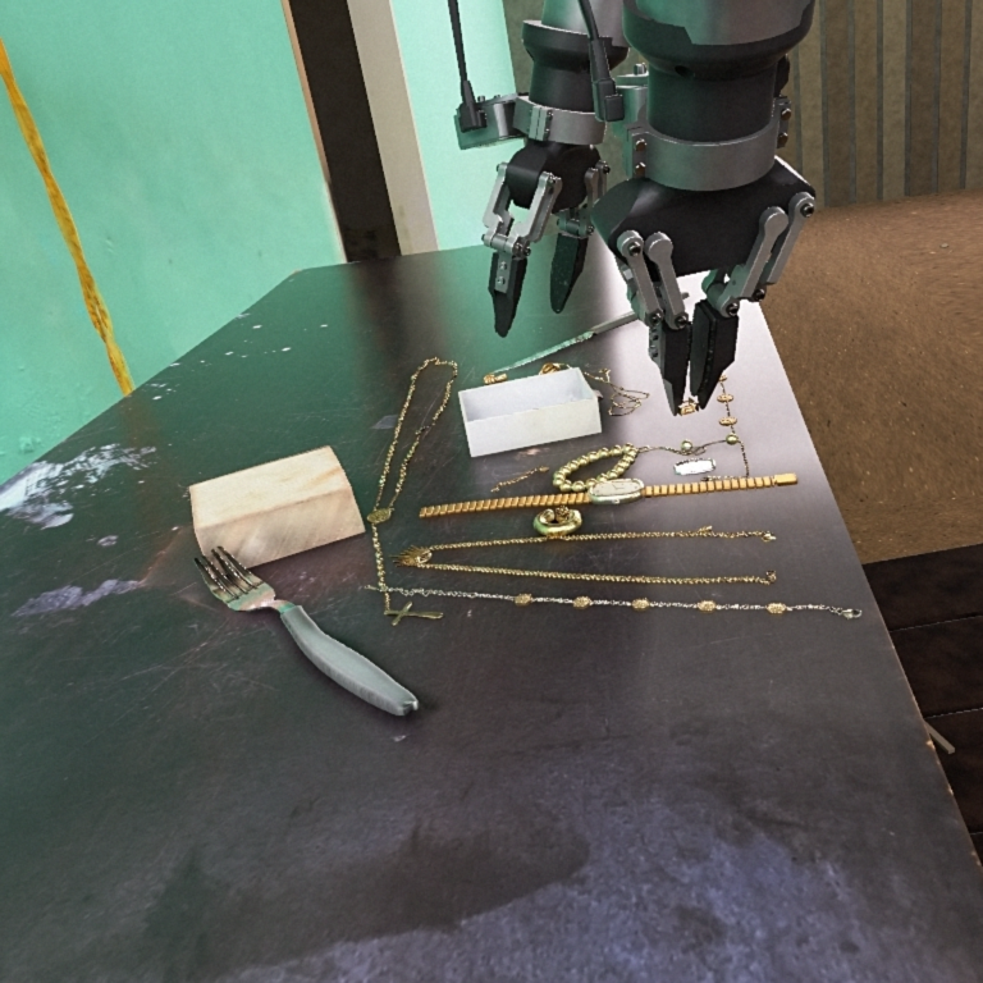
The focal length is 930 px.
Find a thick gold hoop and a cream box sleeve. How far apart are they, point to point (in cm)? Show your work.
Thick gold hoop: pixel (544, 527), depth ≈ 47.6 cm
Cream box sleeve: pixel (280, 507), depth ≈ 50.0 cm
Offset in the image plane ≈ 14.0 cm
Depth offset = 50.0 - 47.6 = 2.4 cm
Distance = √(offset in the image plane² + depth offset²) = √(14.0² + 2.4²) = 14.2 cm
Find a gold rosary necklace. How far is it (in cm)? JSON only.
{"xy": [379, 513], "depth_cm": 53.7}
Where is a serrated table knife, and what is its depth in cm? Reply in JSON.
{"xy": [621, 319], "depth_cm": 78.8}
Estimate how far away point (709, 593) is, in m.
0.407
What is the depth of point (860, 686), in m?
0.336
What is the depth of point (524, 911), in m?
0.274
